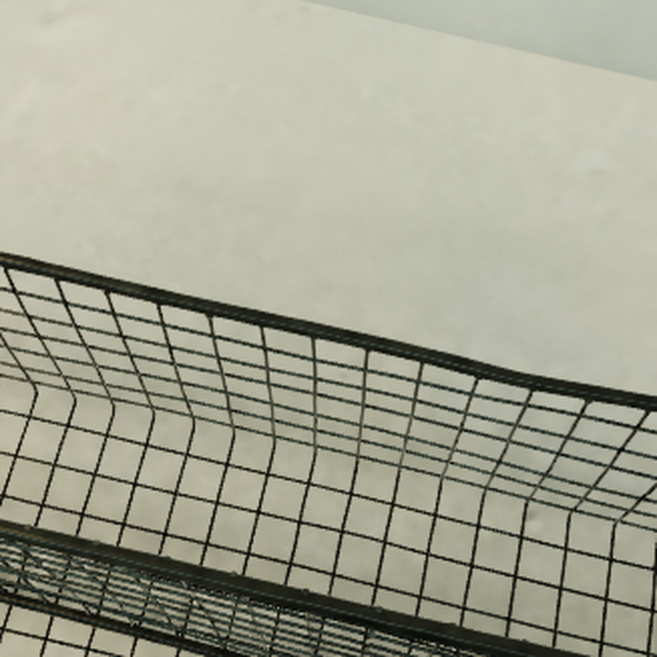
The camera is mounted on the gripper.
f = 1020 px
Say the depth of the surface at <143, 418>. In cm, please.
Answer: 35.7 cm or so.
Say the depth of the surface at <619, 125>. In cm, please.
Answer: 42.1 cm or so.
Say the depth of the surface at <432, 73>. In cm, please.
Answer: 43.2 cm or so.
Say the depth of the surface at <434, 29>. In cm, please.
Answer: 44.3 cm or so.
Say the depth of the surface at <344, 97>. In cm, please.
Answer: 42.6 cm or so.
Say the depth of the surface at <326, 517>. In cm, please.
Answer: 34.1 cm or so.
